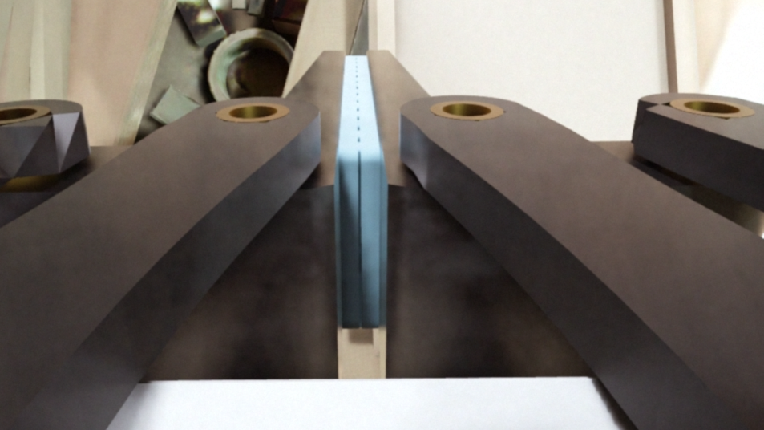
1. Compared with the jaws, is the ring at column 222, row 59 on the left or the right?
Left.
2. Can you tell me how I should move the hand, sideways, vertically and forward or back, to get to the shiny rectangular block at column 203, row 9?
8 cm to the left / 0 cm up / 20 cm forward.
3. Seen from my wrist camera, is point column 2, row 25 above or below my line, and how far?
1 cm up.
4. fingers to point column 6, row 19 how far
14 cm.
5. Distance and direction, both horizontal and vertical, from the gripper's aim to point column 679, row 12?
13 cm to the right / 1 cm up.
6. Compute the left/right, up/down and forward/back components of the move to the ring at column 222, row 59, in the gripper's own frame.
7 cm to the left / 2 cm down / 19 cm forward.
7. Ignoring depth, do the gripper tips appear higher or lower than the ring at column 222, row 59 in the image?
Lower.
